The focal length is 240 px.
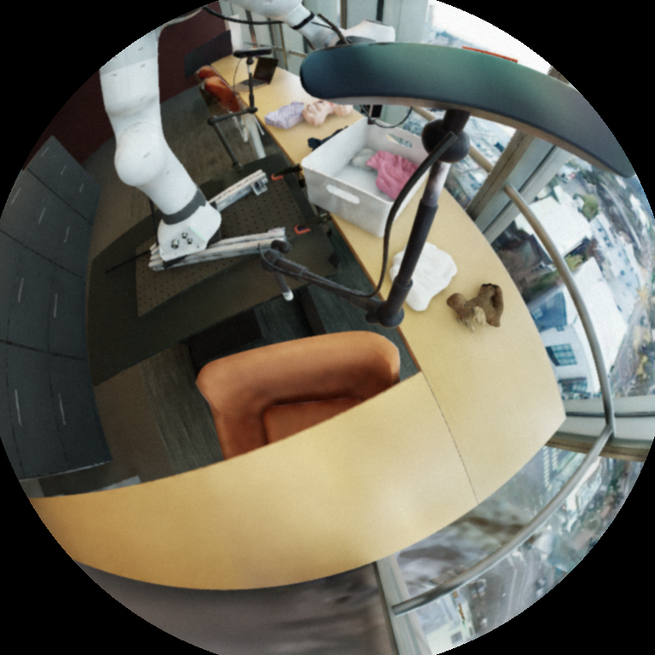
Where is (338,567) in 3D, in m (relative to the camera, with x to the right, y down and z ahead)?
(0.031, 0.693, 0.435)

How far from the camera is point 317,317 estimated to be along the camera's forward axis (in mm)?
1342

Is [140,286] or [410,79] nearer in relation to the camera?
[410,79]

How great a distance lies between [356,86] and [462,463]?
736 mm

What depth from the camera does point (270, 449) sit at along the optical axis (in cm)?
52.9

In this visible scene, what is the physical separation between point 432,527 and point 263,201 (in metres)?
1.108

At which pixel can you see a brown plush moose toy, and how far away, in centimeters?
[478,305], 53.8 centimeters

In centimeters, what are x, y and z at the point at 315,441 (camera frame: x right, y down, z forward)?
(-2.8, 27.6, 53.2)

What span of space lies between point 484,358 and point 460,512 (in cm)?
46.3

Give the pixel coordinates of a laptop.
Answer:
[262,67]

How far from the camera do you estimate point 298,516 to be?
48.3 cm

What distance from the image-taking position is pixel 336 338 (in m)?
0.545

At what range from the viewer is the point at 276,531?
470 millimetres

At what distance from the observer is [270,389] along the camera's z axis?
764 mm

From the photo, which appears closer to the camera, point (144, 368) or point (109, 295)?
point (109, 295)

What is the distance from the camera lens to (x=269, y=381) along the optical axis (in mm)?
692

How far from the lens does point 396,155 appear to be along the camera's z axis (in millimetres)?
671

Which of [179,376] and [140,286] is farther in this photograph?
[179,376]

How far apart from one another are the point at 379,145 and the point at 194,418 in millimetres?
1710
